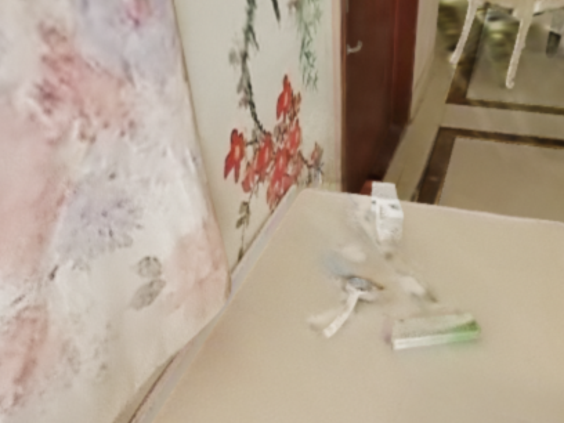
| the green packet near (426, 328) z-depth | 66.0cm |
| more remote of point (393, 221) and point (443, 331) | Point (393, 221) |
| 3D distance between the green packet near (426, 328) and point (373, 195) | 27.0cm |
| est. distance point (448, 335) to point (393, 221) | 21.7cm |
| point (386, 220) depth from viewpoint | 81.9cm |
| 3D distance between point (342, 310) and point (436, 332) | 12.9cm |
| depth to point (436, 332) | 65.3cm |
| point (373, 195) depth estimate | 86.5cm |
